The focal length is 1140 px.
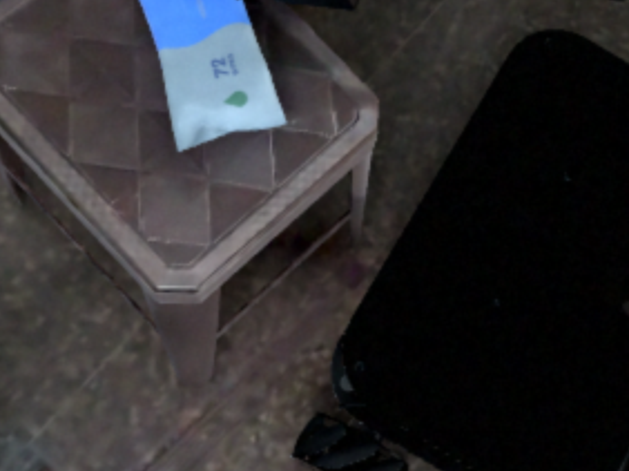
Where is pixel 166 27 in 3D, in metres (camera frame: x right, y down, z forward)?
(-0.146, -0.205, 1.137)

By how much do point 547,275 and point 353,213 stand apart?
0.26m

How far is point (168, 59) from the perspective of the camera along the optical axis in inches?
44.62

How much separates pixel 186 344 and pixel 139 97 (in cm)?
33.8

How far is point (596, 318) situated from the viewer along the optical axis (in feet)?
4.48

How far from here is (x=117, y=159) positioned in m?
1.16

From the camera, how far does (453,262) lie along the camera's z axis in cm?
137.1

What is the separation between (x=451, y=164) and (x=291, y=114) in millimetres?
294

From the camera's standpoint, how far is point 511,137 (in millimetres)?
1412

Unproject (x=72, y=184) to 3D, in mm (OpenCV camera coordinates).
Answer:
(-233, -52, 1148)

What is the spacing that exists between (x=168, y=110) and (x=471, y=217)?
16.26 inches

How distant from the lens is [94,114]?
3.832 feet

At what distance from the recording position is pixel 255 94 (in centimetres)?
112.9

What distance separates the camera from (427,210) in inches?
54.48

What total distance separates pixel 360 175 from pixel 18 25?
1.297ft

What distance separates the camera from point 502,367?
134.6 cm

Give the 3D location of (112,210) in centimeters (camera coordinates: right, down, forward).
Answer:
(-19.5, -2.5, 114.7)
